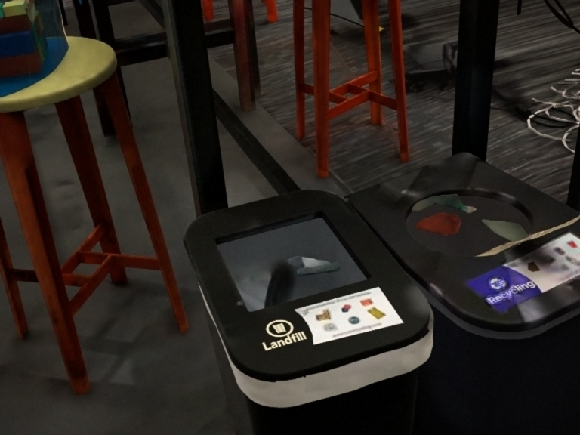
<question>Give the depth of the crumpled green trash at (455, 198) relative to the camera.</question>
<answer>1.2 meters</answer>
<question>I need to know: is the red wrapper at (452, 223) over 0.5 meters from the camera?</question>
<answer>yes</answer>
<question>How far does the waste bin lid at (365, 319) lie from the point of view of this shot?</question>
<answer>1.0 meters</answer>
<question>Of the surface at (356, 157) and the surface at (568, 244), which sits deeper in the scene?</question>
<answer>the surface at (356, 157)</answer>
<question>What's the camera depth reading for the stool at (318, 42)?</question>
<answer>2.2 meters</answer>
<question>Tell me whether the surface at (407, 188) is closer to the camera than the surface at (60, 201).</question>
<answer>yes</answer>
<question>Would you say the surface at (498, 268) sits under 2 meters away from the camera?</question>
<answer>yes</answer>
